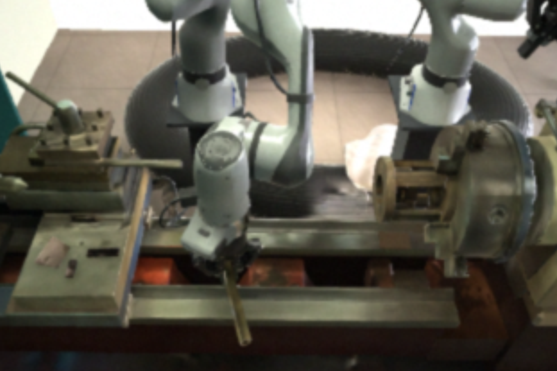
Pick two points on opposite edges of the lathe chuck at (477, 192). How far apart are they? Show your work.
Actual size ≈ 22.0 cm
Opposite edges: (406, 222), (533, 170)
Size in the image = √((533 − 406)² + (222 − 170)²) = 137 px
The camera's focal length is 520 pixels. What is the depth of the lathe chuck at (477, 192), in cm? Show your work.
Depth = focal length × actual size / size in the image = 520 × 22.0 / 137 = 83.5 cm
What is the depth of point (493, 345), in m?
1.16
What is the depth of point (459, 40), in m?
1.20
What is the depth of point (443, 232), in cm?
92.1
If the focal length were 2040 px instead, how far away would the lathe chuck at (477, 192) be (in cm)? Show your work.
Depth = focal length × actual size / size in the image = 2040 × 22.0 / 137 = 327.6 cm
